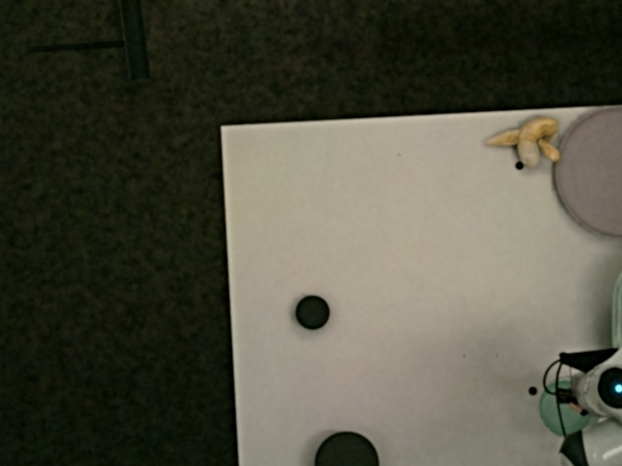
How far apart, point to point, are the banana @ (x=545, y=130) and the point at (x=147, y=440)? Looks like 1.29 metres.
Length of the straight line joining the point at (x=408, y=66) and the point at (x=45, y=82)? Roughly 0.88 metres in a straight line.
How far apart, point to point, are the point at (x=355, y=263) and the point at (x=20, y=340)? Somewhere around 1.07 metres.
